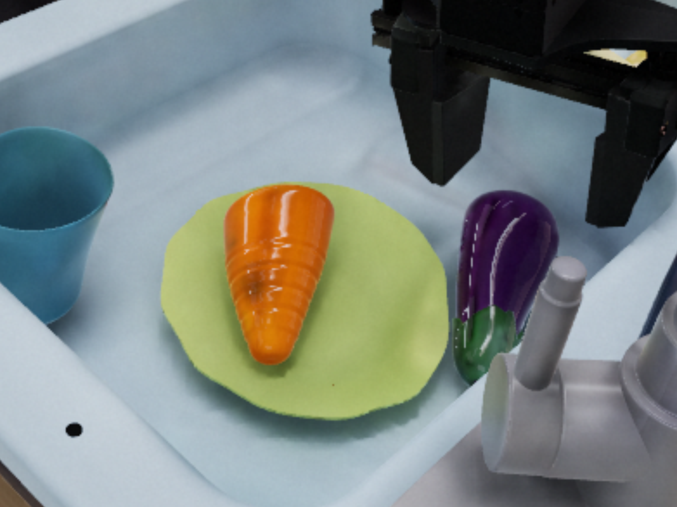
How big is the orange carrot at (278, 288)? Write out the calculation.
Real span ≈ 5.0 cm
Edges: (278, 185), (278, 363)
Span in the image = 363 − 185 = 178 px
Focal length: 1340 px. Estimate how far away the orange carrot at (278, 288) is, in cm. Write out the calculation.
Distance from the camera = focal length × real span / span in the image = 1340 × 5.0 / 178 = 37.6 cm
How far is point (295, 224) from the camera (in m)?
0.370
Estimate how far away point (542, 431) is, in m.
0.260
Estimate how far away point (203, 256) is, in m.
0.388
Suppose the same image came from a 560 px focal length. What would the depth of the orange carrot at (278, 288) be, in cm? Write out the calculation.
Distance from the camera = focal length × real span / span in the image = 560 × 5.0 / 178 = 15.7 cm
